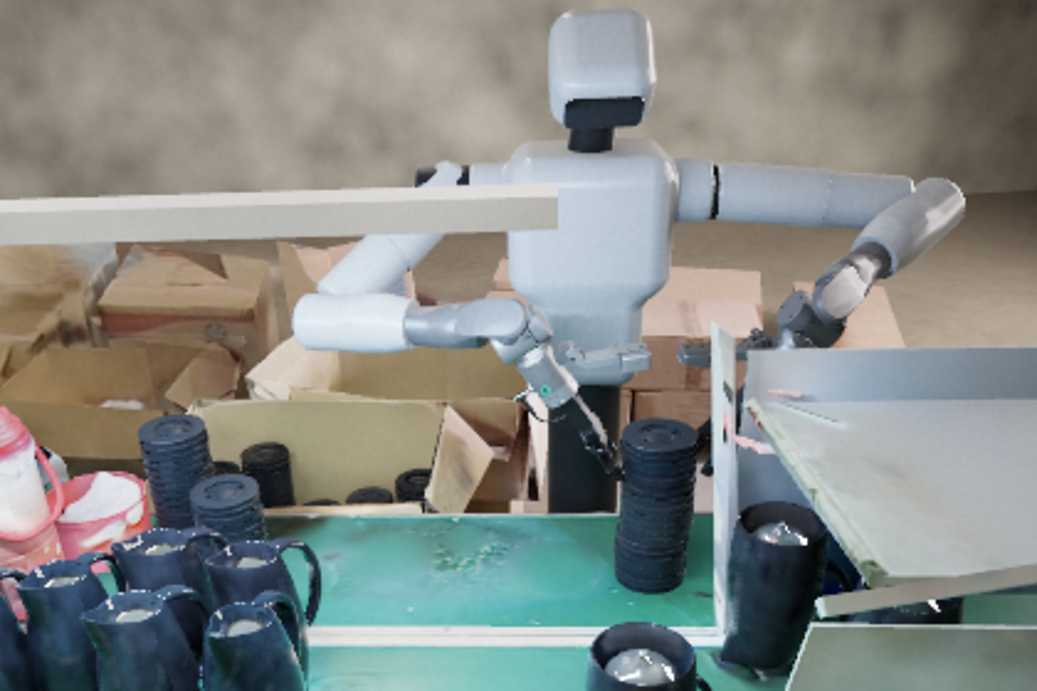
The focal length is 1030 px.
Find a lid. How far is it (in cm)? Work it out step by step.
Location: (660, 433)
Edges: (622, 440), (696, 440)
Size in pixels = 696 − 622 = 74 px
Real size ≈ 10.8 cm
Depth = focal length × real size ÷ size in pixels = 1030 × 10.8 ÷ 74 = 150.3 cm
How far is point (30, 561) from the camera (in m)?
1.59
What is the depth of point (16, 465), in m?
1.52
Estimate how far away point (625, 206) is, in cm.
156.2
